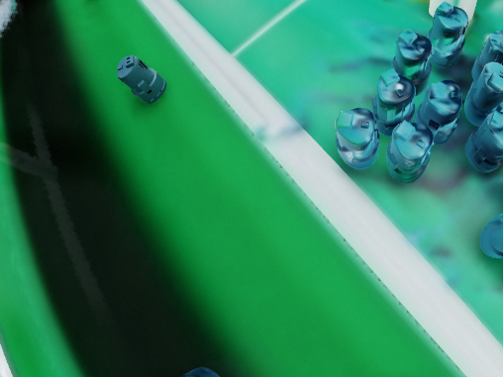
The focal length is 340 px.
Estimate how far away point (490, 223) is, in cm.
27.4
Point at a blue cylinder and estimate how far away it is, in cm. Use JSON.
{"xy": [148, 78], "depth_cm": 43.3}
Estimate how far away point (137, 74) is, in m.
0.415
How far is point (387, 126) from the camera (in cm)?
32.9
